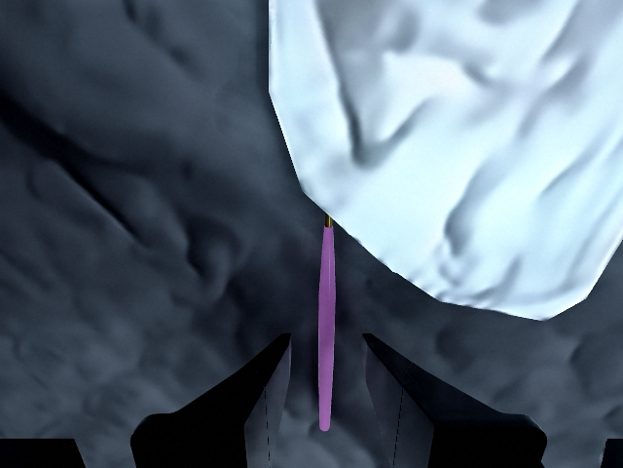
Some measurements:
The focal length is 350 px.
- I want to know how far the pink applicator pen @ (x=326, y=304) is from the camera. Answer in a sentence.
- The distance from the camera to the pink applicator pen @ (x=326, y=304) comes out to 154mm.
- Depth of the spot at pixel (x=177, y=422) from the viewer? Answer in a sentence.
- The z-distance from the camera to the spot at pixel (x=177, y=422) is 87mm.
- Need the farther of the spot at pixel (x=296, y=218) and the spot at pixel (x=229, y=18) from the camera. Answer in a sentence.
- Of the two, the spot at pixel (x=296, y=218) and the spot at pixel (x=229, y=18), the farther is the spot at pixel (x=296, y=218).
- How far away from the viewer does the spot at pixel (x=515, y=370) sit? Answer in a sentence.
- The spot at pixel (x=515, y=370) sits 179mm from the camera.
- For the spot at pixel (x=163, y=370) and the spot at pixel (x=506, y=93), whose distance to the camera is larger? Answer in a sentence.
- When the spot at pixel (x=163, y=370) and the spot at pixel (x=506, y=93) are compared by camera distance, the farther is the spot at pixel (x=163, y=370).
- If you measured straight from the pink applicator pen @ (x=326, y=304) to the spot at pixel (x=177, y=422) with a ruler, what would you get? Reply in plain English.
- Straight-line distance, the pink applicator pen @ (x=326, y=304) to the spot at pixel (x=177, y=422): 79mm.
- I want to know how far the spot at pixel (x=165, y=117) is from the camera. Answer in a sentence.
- The camera sees the spot at pixel (x=165, y=117) at a depth of 136mm.
